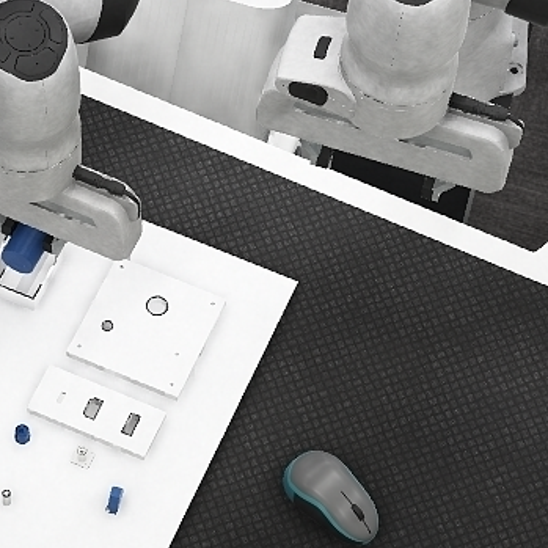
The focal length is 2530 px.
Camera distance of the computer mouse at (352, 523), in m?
2.17
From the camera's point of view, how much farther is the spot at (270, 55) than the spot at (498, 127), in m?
0.62
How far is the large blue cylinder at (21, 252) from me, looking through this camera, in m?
2.21
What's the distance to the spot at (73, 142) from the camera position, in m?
2.07
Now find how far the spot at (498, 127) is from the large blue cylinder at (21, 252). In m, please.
0.50
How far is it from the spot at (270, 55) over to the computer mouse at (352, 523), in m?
0.57
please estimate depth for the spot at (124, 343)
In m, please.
2.25
